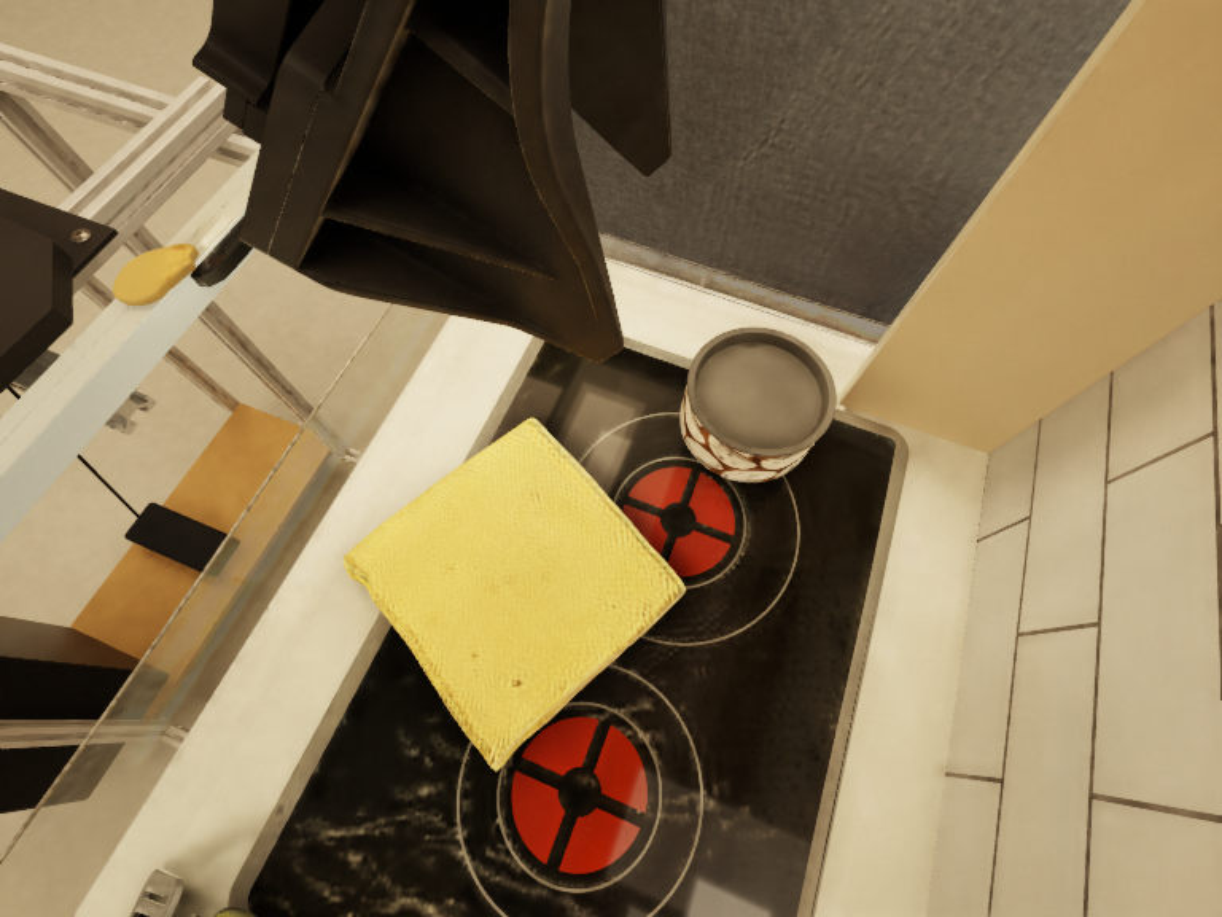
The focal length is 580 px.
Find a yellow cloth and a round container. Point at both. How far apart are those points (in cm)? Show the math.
Yellow cloth: pixel (454, 577), depth: about 23.6 cm
Round container: pixel (761, 429), depth: about 24.8 cm
Difference in the image plane: about 14.3 cm
Depth difference = 24.8 - 23.6 = 1.2 cm
Straight-line distance = sqrt(difference in the image plane^2 + depth difference^2) = sqrt(14.3^2 + 1.2^2) = 14.4 cm
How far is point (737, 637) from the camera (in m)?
0.24
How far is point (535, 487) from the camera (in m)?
0.25
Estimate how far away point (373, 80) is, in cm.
7.4
